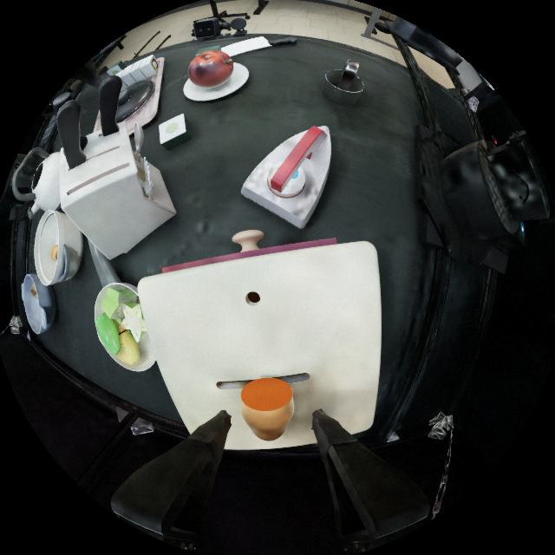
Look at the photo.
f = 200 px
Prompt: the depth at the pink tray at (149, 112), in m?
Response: 0.187 meters

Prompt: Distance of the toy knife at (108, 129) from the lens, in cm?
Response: 8.4 centimeters

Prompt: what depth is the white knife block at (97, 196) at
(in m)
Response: 0.093 meters

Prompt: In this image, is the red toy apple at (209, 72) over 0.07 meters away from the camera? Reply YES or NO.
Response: YES

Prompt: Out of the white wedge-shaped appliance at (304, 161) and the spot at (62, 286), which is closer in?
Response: The white wedge-shaped appliance at (304, 161)

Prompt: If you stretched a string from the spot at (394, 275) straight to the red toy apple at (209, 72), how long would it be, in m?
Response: 0.352 meters

